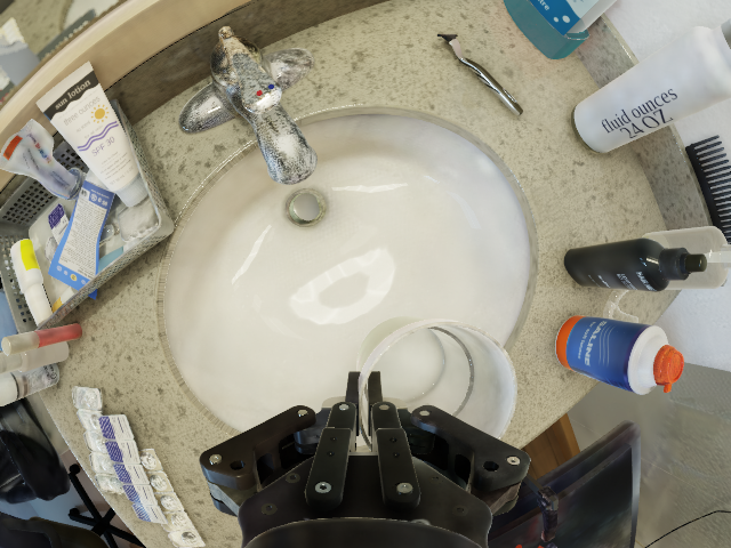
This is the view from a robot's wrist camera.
### Work out how far the white squeeze tube at pixel (75,98) is from the camera's viewpoint. Give it in millimetres.
193 mm

### The bottle at pixel (605,353) and the white squeeze tube at pixel (75,98): distance (millimetres)?
526 mm

### How far is the bottle at pixel (605,353) from where the picture was taken (millimetres)?
260 mm

### From the camera, how far is the surface at (658,82) (millimetres)?
204 mm

### From this vantage point, how far off is the surface at (366,196) (millimetres)?
472 mm

### Give me the depth of the surface at (642,65). Give it in millimetres.
219 mm

### i need the depth for the surface at (533,89)
Give it in millimetres.
350 mm

